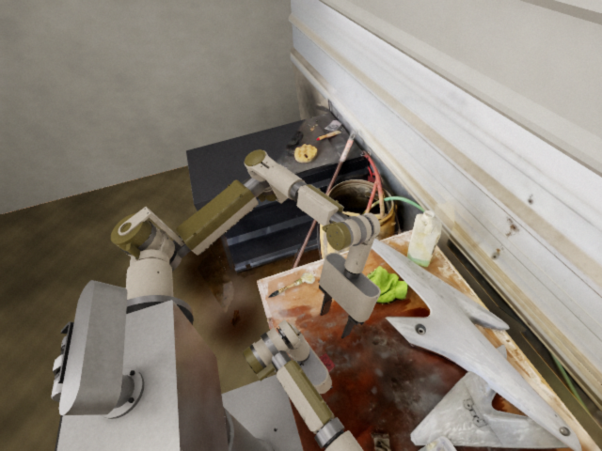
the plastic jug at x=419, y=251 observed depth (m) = 1.185
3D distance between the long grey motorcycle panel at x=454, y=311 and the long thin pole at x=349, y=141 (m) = 1.084
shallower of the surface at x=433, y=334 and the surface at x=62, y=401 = surface at x=62, y=401
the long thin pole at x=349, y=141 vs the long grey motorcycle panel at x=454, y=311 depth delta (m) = 0.767
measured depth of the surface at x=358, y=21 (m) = 1.496
